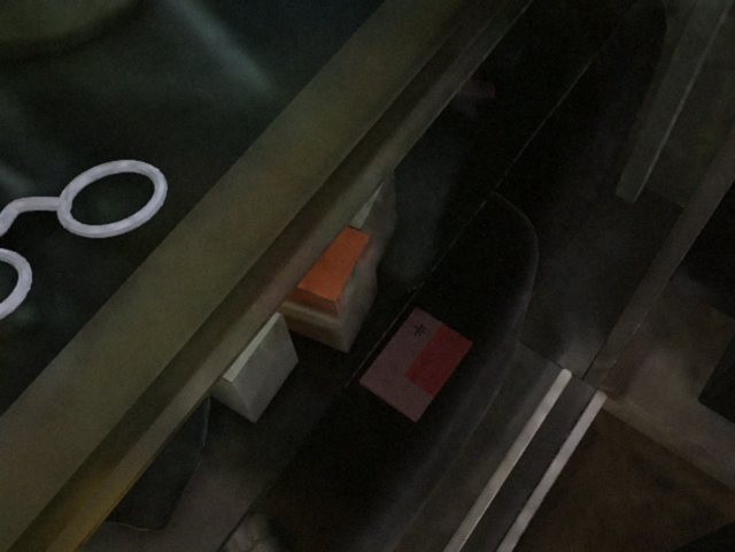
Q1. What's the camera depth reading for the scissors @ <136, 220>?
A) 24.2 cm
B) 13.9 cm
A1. A

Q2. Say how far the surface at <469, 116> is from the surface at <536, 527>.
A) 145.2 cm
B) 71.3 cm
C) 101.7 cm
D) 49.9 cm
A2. D

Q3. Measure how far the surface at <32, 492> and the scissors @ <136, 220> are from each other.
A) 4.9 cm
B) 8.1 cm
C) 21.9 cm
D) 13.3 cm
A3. B

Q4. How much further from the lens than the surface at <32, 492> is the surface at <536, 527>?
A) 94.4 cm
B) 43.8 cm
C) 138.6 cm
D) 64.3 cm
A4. D

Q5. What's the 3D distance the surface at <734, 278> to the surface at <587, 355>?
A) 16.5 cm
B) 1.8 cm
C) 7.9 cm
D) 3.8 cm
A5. A

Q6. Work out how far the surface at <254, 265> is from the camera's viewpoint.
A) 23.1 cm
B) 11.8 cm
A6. A

